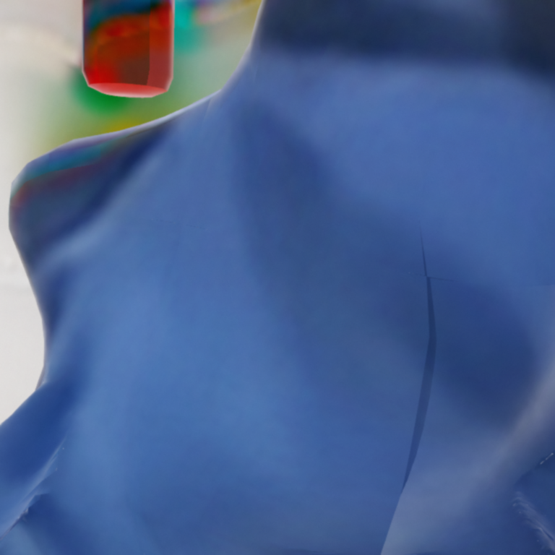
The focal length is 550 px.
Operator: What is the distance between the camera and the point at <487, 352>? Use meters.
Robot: 0.059 m
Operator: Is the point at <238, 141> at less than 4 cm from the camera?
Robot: no
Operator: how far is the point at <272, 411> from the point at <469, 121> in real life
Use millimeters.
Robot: 41 mm
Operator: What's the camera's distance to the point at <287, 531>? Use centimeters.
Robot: 7.5 cm
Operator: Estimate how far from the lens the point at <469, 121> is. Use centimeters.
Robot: 6.1 cm
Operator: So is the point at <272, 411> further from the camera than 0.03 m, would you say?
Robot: yes
